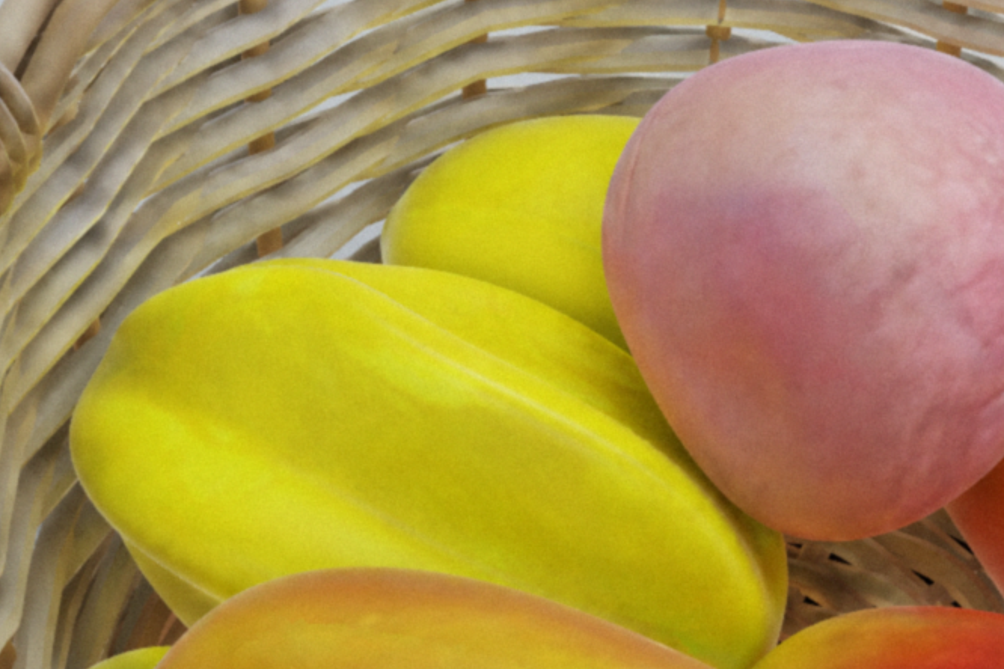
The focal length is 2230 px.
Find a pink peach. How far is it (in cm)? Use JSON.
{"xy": [849, 202], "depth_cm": 24.6}
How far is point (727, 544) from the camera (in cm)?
27.3
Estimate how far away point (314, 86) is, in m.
0.306
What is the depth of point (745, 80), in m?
0.261
